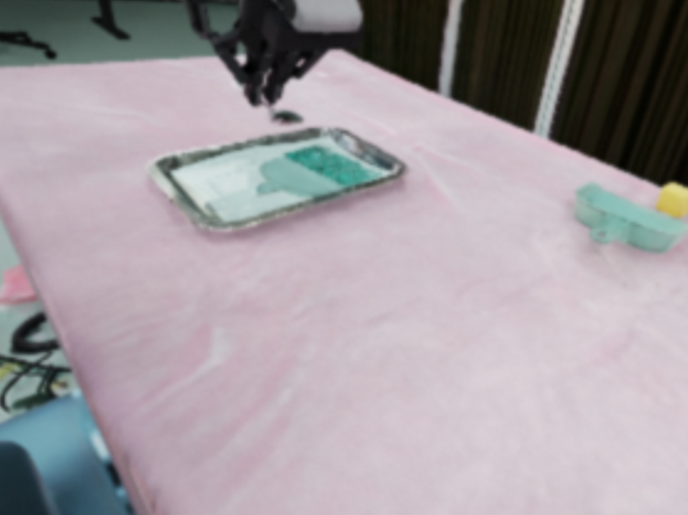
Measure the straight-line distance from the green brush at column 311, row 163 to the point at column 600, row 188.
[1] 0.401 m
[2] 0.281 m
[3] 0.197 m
[1] 0.401 m
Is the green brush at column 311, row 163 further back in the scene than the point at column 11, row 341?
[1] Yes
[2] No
[2] No
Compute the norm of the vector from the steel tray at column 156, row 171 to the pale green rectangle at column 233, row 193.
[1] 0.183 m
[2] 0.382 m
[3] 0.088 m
[3] 0.088 m
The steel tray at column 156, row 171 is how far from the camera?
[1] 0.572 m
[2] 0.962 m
[1] 0.572 m
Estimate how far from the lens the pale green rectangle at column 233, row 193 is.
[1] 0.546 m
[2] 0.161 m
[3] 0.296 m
[1] 0.546 m
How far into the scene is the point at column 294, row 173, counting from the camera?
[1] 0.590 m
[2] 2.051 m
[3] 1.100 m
[1] 0.590 m
